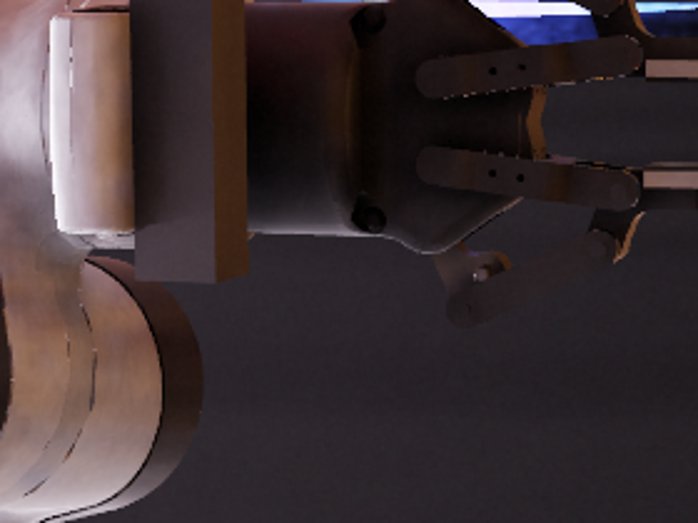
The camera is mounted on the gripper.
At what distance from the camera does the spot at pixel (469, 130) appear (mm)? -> 546 mm
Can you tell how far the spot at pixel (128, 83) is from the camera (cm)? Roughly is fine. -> 51 cm
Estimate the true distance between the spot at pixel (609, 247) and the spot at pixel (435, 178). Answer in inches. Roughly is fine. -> 2 in
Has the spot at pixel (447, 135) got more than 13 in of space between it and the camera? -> yes
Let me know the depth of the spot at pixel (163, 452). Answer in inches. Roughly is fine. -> 26 in
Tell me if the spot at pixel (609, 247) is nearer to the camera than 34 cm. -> no
